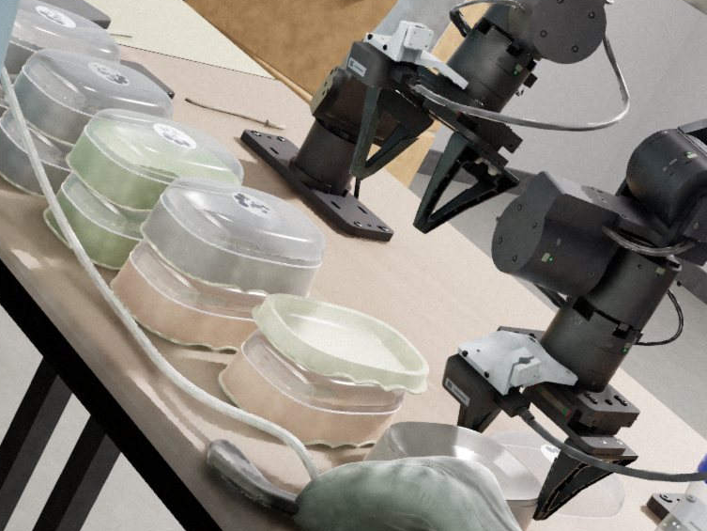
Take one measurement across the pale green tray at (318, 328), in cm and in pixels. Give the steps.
Real size ≈ 14.1 cm
Edge pixels: (252, 317), (429, 368)
Apparent size = √((429 - 252)² + (368 - 317)²) = 184 px
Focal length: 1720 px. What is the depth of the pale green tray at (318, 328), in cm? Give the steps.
Depth = focal length × real size / apparent size = 1720 × 14.1 / 184 = 131.8 cm
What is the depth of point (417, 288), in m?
1.654
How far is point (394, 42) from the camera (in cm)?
127.2
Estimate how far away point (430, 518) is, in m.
1.054
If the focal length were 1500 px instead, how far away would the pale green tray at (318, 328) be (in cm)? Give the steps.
Depth = focal length × real size / apparent size = 1500 × 14.1 / 184 = 114.9 cm
